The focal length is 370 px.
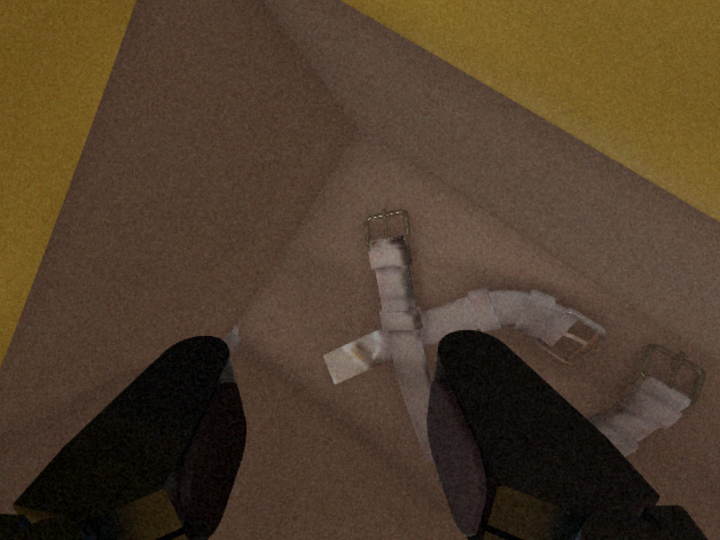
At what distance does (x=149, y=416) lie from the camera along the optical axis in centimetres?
9.0

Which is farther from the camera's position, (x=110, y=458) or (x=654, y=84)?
(x=110, y=458)

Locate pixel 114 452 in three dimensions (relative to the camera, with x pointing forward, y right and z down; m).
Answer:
(0.083, -0.055, 0.040)

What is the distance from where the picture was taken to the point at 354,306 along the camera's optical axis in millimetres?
240

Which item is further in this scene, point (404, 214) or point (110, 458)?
point (404, 214)

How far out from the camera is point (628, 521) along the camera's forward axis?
0.073m

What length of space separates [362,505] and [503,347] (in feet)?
0.499

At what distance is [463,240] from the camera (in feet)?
0.692

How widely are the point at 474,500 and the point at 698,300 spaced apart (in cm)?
7.6

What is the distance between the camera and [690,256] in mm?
74

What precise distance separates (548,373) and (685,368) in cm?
5.9

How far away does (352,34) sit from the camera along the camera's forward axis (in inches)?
2.89

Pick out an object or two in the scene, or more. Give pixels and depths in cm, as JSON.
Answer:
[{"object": "buckle strap", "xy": [401, 317], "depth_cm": 21.4}]

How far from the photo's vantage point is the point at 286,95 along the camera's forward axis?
0.415 feet

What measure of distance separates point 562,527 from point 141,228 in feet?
0.418

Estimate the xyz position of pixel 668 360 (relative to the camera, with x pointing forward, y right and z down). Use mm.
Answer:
(199, 150, 43)

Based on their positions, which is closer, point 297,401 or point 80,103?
point 80,103

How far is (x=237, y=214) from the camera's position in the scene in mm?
157
